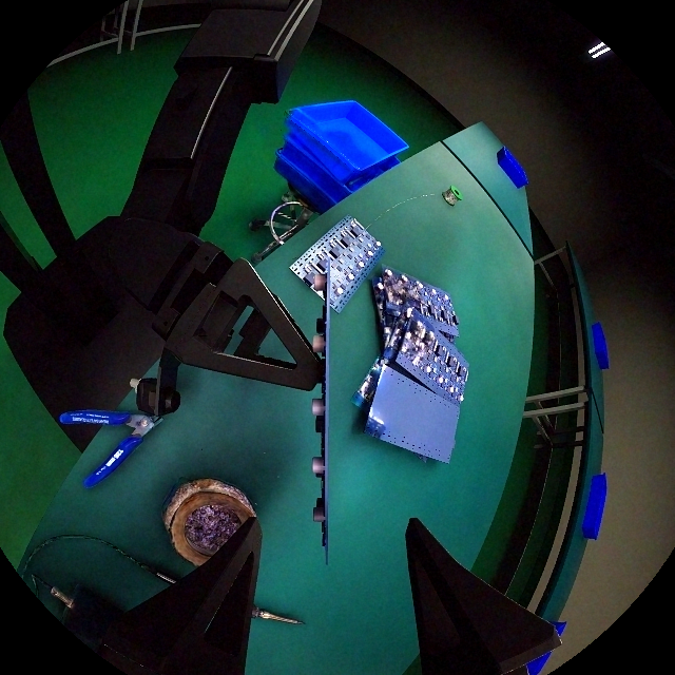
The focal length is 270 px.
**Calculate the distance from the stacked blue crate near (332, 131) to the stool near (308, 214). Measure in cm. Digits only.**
35.1

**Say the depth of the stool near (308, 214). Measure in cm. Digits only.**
100.7

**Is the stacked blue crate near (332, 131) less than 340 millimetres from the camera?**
no

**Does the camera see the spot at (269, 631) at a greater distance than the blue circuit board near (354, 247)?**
no

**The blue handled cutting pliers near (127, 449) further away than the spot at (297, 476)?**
no

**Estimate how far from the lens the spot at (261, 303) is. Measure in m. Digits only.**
0.142

